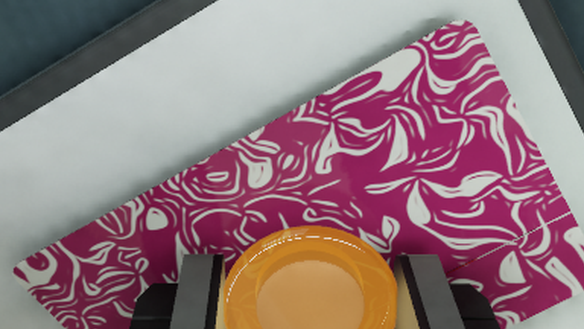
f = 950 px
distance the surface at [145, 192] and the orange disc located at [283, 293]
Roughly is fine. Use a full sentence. The surface at [145, 192] and the orange disc located at [283, 293] are 3cm apart.
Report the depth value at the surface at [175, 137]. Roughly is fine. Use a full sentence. The estimated depth of the surface at [175, 137] from the camera is 16cm.
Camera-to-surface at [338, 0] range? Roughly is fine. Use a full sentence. In camera coordinates, the surface at [338, 0] has a depth of 15cm.
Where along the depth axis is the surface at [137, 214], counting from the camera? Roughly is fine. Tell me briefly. The surface at [137, 214] lies at roughly 16cm from the camera.
